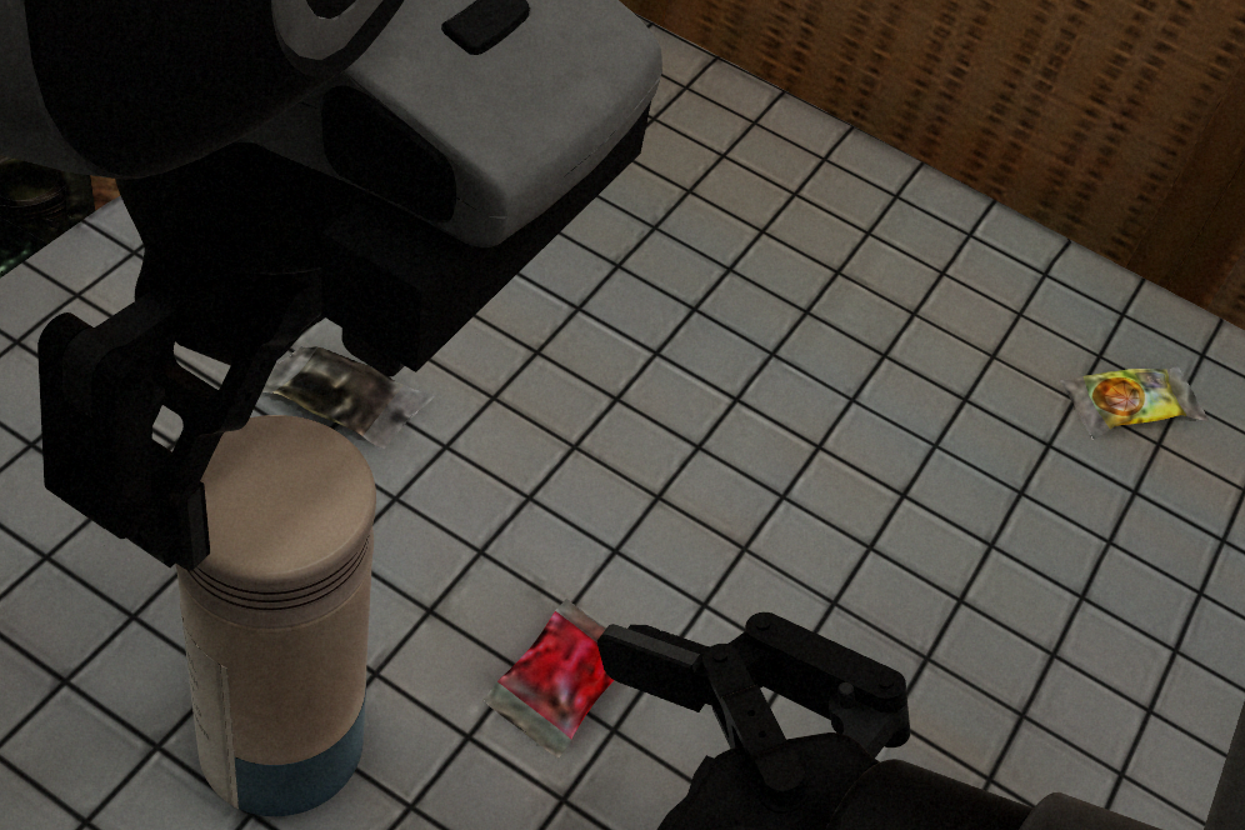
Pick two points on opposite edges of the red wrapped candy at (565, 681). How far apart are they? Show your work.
Physical size ≈ 3.7 cm
Endpoints: (526, 651), (594, 703)
Size in pixels = √((594 − 526)² + (703 − 651)²) = 86 px
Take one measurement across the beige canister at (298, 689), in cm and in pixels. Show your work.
Physical size ≈ 6.2 cm
Endpoints: (191, 697), (366, 685)
Size in pixels = √((366 − 191)² + (697 − 685)²) = 175 px
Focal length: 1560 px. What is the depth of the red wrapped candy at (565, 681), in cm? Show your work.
Depth = focal length × physical size / size in pixels = 1560 × 3.7 / 86 = 67.1 cm
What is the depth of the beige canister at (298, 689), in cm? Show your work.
Depth = focal length × physical size / size in pixels = 1560 × 6.2 / 175 = 55.3 cm
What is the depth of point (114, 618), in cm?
64.9
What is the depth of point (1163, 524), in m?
0.770
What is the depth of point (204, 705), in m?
0.554
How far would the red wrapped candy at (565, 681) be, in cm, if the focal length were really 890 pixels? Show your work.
Depth = focal length × physical size / size in pixels = 890 × 3.7 / 86 = 38.3 cm
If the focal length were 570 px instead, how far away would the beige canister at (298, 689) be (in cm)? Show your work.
Depth = focal length × physical size / size in pixels = 570 × 6.2 / 175 = 20.2 cm
